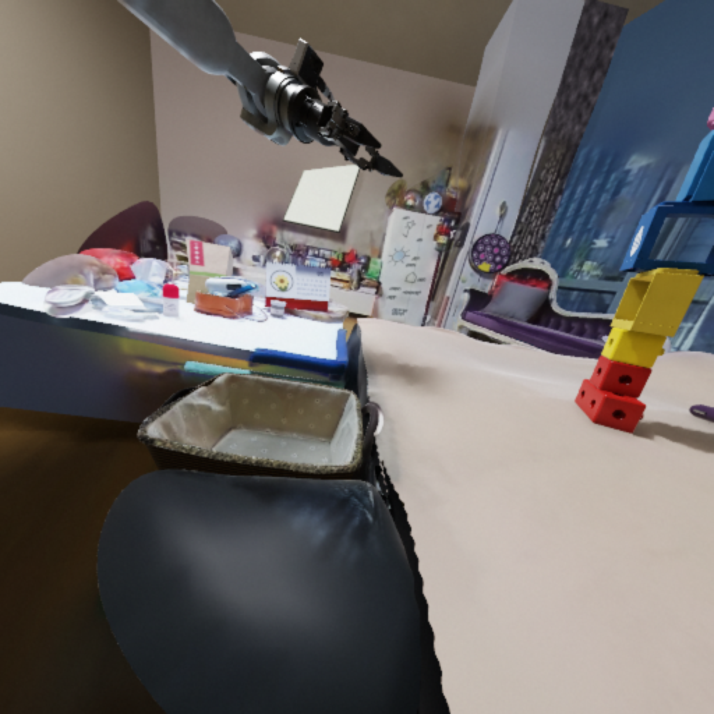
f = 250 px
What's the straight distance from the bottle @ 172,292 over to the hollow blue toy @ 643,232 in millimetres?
859 mm.
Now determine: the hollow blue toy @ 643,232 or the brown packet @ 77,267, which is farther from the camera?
The brown packet.
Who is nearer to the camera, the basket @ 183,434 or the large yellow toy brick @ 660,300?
The large yellow toy brick.
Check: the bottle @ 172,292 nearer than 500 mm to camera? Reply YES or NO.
NO.
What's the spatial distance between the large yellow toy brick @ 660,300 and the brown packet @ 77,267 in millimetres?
1160 mm.
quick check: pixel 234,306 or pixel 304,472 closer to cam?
Pixel 304,472.
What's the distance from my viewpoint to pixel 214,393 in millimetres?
382 mm.
